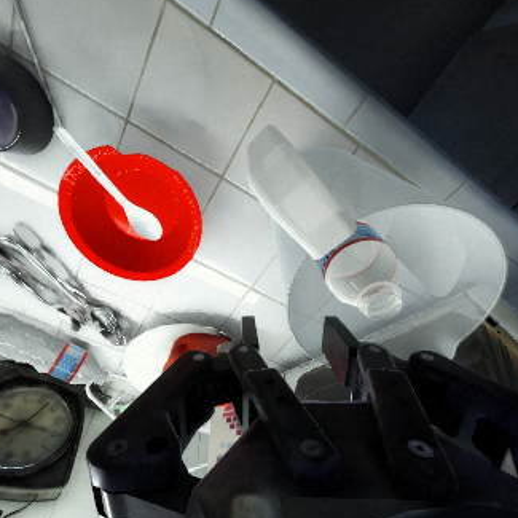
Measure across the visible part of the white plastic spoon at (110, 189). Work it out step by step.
Actual size ~ 14.7 cm
Edges: (57, 136), (159, 238)
Size in pixels = sqrt((159 - 57)**2 + (238 - 136)**2) = 144 px
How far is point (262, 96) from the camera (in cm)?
29.1
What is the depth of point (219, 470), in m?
0.072
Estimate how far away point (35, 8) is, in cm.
25.6
